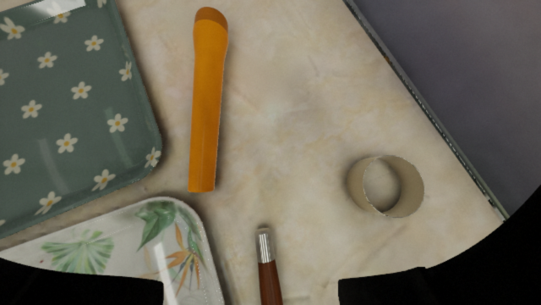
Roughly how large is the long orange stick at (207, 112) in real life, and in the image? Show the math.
True size ≈ 22.6 cm
Edge pixels: (205, 192), (211, 7)
Size in pixels = √((211 − 205)² + (192 − 7)²) = 185 px
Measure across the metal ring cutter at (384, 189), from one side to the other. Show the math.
True size ≈ 7.0 cm
Edge pixels: (379, 215), (392, 155)
Size in pixels = √((392 − 379)² + (215 − 155)²) = 61 px
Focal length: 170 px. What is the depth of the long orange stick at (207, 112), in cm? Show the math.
Depth = focal length × true size ÷ size in pixels = 170 × 22.6 ÷ 185 = 20.8 cm
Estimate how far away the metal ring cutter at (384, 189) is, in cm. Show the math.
Depth = focal length × true size ÷ size in pixels = 170 × 7.0 ÷ 61 = 19.5 cm
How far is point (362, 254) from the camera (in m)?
0.204
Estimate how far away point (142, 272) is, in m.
0.196
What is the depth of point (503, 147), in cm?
23.1
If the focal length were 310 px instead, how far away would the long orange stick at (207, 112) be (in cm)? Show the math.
Depth = focal length × true size ÷ size in pixels = 310 × 22.6 ÷ 185 = 37.9 cm
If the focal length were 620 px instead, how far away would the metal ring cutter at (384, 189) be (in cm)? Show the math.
Depth = focal length × true size ÷ size in pixels = 620 × 7.0 ÷ 61 = 71.1 cm
